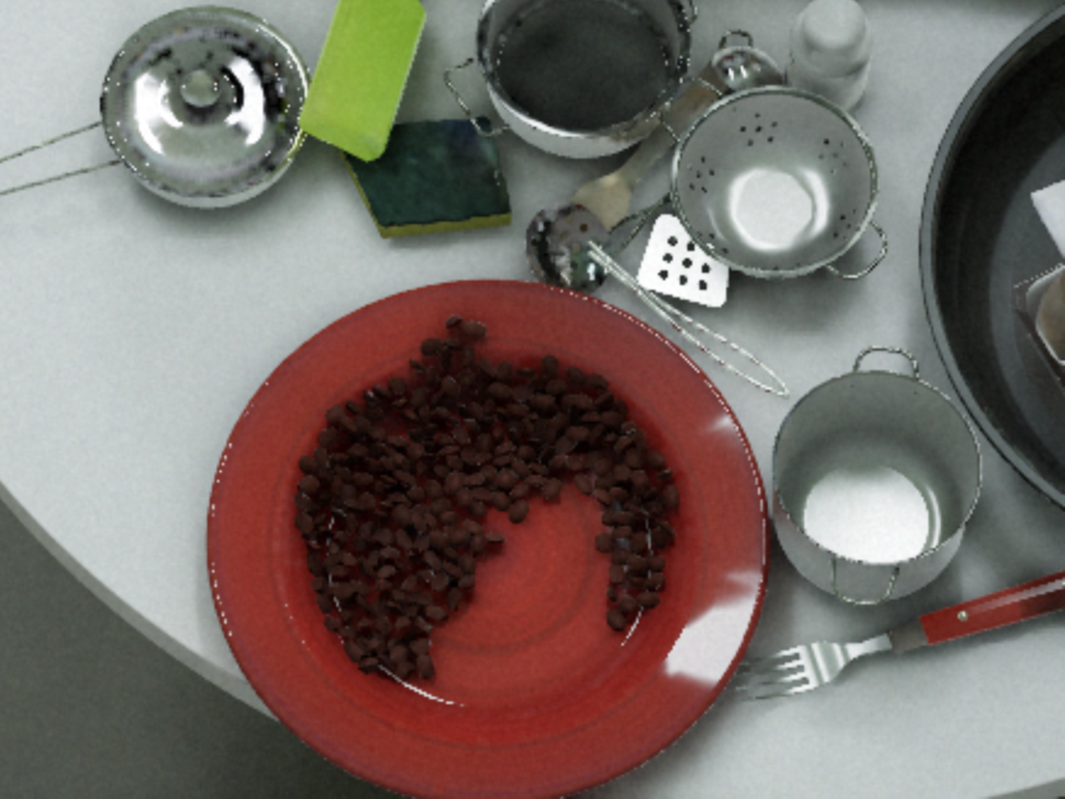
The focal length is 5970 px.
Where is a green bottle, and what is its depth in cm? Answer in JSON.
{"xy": [347, 110], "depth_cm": 280.1}
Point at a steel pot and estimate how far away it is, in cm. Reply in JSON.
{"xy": [569, 79], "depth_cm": 284.9}
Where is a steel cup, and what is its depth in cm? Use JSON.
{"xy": [849, 517], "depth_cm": 275.6}
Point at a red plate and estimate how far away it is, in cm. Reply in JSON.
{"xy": [522, 656], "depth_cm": 272.9}
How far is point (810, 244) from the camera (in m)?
2.80
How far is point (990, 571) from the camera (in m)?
2.74
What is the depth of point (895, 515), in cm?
275.6
